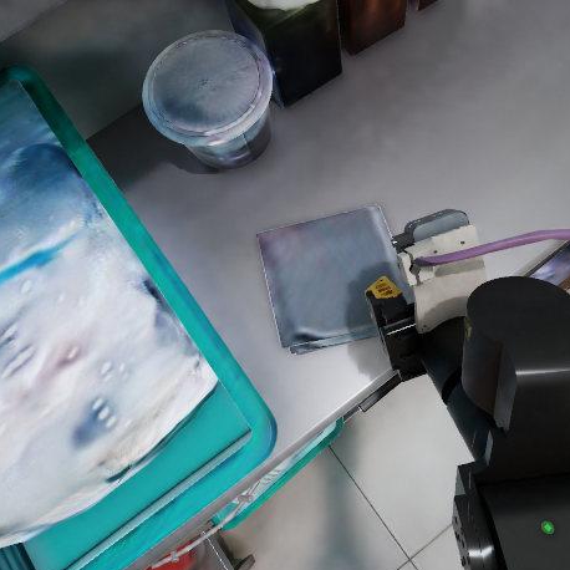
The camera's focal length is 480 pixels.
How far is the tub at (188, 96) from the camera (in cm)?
50.9
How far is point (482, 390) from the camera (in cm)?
26.3
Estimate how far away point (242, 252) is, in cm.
55.2
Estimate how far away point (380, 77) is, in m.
0.600
